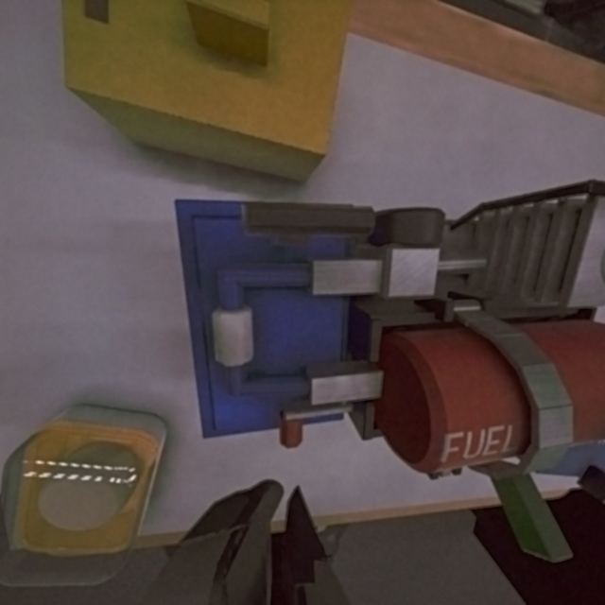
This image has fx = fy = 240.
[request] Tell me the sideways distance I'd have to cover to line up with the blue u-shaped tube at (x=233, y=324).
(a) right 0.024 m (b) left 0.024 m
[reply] b
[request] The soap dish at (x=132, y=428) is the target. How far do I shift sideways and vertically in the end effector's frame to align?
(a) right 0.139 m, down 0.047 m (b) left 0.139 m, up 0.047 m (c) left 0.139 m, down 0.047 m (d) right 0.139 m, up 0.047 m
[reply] c
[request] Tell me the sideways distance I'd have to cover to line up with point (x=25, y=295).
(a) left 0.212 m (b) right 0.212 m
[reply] a
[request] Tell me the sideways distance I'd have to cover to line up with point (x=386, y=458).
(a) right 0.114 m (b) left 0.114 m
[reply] a
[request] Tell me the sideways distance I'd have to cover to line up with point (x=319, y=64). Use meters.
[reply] Right 0.017 m.
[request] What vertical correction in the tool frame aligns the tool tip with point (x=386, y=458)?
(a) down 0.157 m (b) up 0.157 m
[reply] a
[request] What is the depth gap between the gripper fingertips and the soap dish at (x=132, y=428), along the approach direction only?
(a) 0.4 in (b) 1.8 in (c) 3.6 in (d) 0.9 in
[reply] c
